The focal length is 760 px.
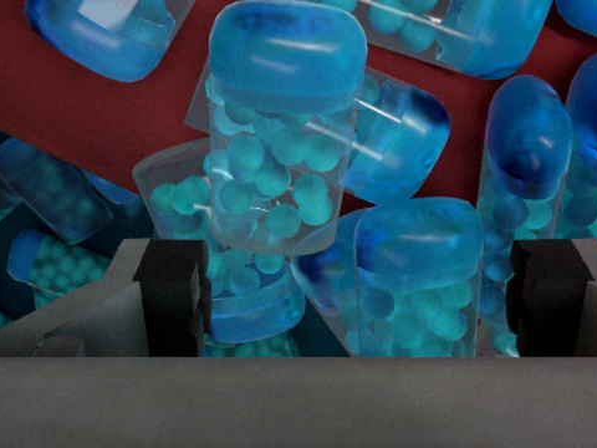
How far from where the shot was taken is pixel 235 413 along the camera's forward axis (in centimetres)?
8.1

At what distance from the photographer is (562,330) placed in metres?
0.125

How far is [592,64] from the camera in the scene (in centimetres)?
19.6

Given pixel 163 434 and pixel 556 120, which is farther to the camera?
pixel 556 120

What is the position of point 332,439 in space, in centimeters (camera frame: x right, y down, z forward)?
(0.3, 2.2, 7.7)

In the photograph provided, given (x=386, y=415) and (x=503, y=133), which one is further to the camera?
(x=503, y=133)

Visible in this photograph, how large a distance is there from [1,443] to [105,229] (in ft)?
1.360

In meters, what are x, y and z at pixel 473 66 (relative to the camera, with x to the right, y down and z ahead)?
(0.045, -0.040, 0.193)

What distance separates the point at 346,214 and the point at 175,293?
0.120 m

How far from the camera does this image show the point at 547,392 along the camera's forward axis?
8.2cm

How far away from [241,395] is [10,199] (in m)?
0.403

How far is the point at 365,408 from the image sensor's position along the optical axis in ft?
0.265

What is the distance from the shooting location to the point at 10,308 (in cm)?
52.4

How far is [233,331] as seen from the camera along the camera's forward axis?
24.7cm

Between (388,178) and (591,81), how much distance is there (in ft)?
0.192

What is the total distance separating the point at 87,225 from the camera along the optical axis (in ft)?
1.465

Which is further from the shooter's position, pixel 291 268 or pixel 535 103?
pixel 291 268
